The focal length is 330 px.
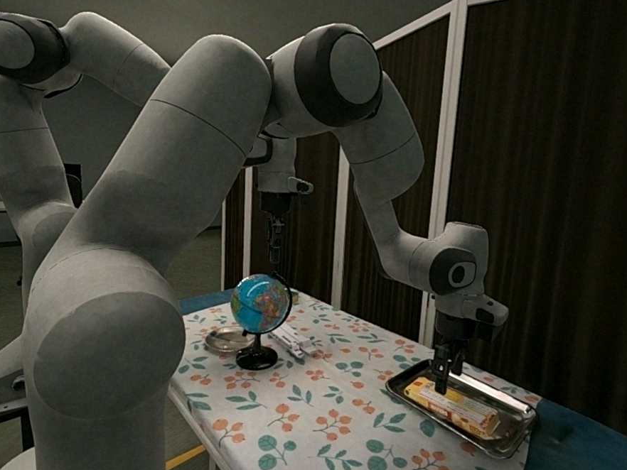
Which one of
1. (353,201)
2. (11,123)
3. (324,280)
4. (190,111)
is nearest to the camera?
(190,111)

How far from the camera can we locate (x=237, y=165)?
338 millimetres

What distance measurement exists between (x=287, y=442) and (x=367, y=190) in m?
0.469

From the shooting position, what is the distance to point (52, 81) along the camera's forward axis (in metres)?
0.578

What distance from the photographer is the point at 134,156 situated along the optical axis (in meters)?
0.288

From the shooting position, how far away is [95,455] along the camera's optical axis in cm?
28.8

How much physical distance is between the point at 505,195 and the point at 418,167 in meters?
0.617

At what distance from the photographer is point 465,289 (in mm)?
624

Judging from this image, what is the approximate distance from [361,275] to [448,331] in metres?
0.782

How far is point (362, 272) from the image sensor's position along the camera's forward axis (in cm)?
142.9

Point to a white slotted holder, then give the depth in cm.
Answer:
(286, 333), 97.1 cm

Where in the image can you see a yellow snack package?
(476, 422)

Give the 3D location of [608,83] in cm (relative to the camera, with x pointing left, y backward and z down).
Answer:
(-73.6, -80.0, -38.1)

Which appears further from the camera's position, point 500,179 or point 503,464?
point 500,179

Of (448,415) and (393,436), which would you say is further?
(448,415)

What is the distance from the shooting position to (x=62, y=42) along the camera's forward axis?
0.541 meters

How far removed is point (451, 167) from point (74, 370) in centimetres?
102.5

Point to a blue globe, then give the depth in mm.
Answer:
(264, 306), 772 mm

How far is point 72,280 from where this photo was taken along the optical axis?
244 mm

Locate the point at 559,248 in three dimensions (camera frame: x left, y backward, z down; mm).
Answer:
(-673, -897, 33)
